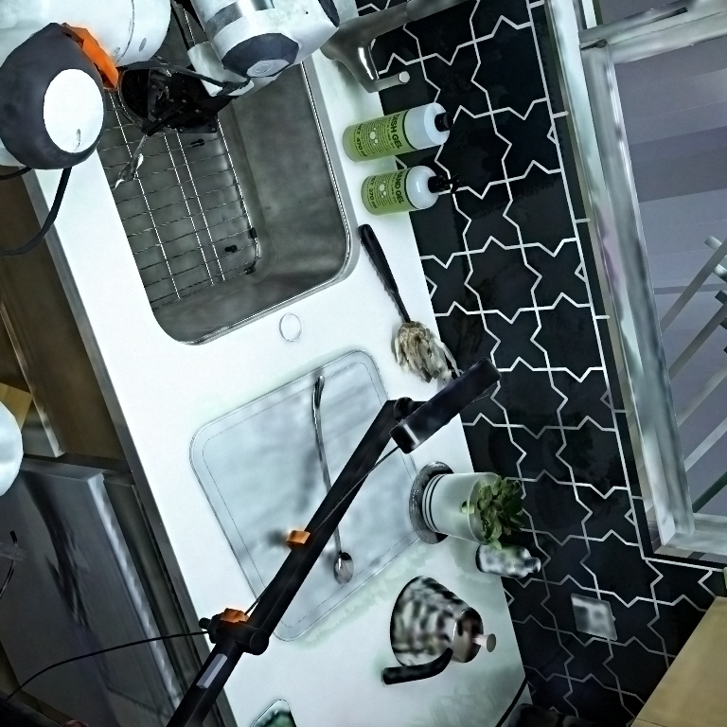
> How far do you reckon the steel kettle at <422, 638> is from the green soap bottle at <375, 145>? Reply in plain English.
A string stretched from the steel kettle at <422, 638> to the green soap bottle at <375, 145> would measure 2.6 feet.
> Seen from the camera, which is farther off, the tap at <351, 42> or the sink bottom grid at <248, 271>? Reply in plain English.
Of the tap at <351, 42> and the sink bottom grid at <248, 271>, the one sitting further away is the sink bottom grid.
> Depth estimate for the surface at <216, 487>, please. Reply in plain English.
The surface at <216, 487> appears at a camera distance of 4.0 feet.
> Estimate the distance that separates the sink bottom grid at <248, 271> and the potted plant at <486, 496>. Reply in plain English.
Measured in 3D, the distance from the sink bottom grid at <248, 271> to the potted plant at <486, 496> is 1.9 feet.
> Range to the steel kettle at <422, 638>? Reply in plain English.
In camera coordinates, the steel kettle at <422, 638> has a depth of 4.7 feet.
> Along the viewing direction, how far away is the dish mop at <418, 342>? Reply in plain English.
Seen from the camera, the dish mop at <418, 342> lies at a depth of 4.9 feet.
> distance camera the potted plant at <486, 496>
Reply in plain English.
From the lens, the potted plant at <486, 496> is about 4.7 feet away.
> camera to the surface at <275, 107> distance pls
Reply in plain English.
Measured from the camera, the surface at <275, 107> is 4.7 feet away.
